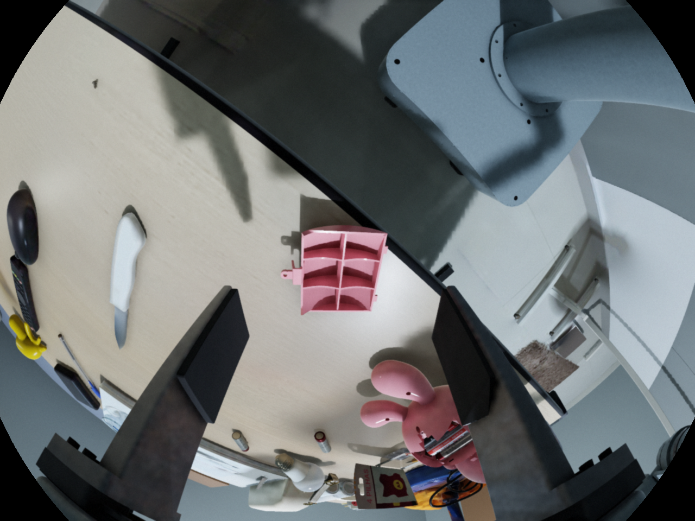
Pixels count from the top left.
* **3D distance between the white light bulb at pixel 313,474 and the pink battery cover at pixel 322,278:** 0.358 meters
* **the black case at pixel 83,397–the white handled knife at pixel 122,252 distance:** 0.466 meters
* **depth reading for the point at 364,284:** 0.168 meters
* **range to the white light bulb at pixel 313,474:** 0.316 meters
* **measured distance the point at 405,210 to the point at 508,300:** 0.754 meters
